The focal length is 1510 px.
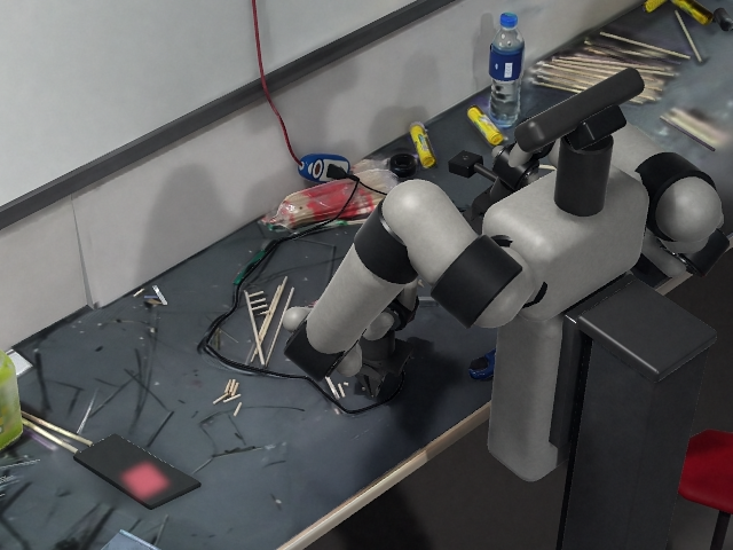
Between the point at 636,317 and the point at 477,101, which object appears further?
the point at 477,101

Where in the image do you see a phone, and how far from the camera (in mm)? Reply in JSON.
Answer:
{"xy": [147, 480], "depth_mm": 2203}

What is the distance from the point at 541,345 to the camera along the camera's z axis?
5.954 ft

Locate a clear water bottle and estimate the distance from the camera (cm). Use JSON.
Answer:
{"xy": [510, 78], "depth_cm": 281.8}

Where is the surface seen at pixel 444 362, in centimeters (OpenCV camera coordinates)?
(12.5, 14.0, 240.8)

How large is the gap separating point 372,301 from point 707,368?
187.4 centimetres

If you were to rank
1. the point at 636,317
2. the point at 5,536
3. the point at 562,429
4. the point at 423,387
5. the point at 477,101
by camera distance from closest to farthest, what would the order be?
the point at 636,317 → the point at 562,429 → the point at 5,536 → the point at 423,387 → the point at 477,101

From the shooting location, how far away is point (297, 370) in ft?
7.84

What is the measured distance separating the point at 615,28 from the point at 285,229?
0.95 m

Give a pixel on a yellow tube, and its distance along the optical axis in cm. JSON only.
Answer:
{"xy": [482, 124], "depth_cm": 286.2}

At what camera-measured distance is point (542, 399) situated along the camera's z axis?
73.73 inches

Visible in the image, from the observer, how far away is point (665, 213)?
1.81m

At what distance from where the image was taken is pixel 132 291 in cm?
252.9

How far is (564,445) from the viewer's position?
1969mm

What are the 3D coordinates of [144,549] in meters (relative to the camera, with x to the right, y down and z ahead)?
(-0.301, 0.372, 2.051)

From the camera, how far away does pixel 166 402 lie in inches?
91.90

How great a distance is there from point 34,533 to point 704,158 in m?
1.43

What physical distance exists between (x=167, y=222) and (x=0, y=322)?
327 mm

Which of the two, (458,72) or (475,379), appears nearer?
(475,379)

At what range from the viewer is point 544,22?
302.9cm
